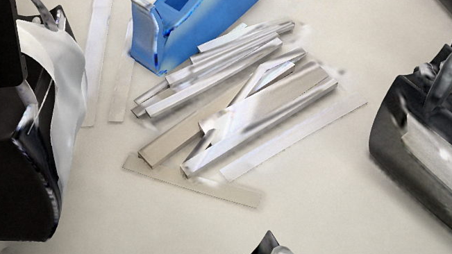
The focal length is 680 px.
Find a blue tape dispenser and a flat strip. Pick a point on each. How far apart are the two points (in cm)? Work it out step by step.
Blue tape dispenser: pixel (178, 14), depth ~ 91.6 cm
Flat strip: pixel (132, 161), depth ~ 82.6 cm
Difference in the image plane ~ 19.2 cm
Depth difference = 91.6 - 82.6 = 9.0 cm
Straight-line distance = sqrt(difference in the image plane**2 + depth difference**2) = sqrt(19.2**2 + 9.0**2) = 21.2 cm
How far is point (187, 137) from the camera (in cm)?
83.7
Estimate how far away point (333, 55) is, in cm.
93.9
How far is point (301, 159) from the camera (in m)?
0.821
